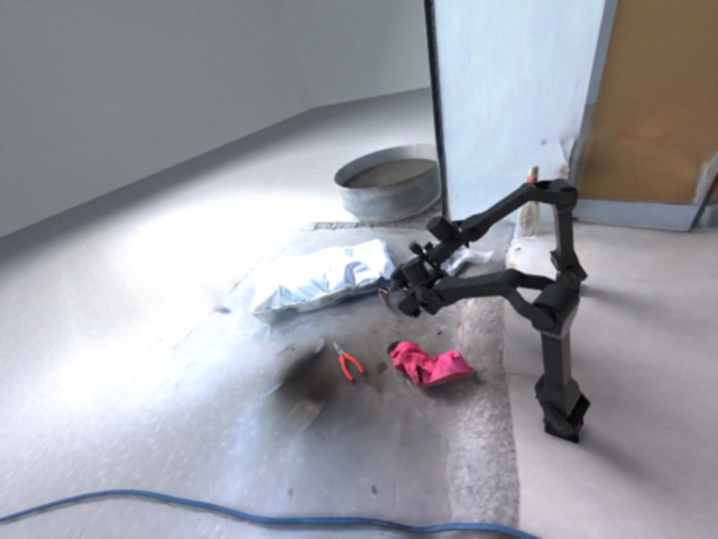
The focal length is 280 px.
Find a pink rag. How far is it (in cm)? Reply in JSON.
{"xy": [412, 359], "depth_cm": 90.6}
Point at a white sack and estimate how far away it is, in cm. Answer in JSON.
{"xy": [355, 268], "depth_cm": 128.3}
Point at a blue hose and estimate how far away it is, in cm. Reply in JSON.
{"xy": [448, 528], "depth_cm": 60.3}
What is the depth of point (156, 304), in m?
1.700
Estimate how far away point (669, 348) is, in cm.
75.2
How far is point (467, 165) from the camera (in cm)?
127.2
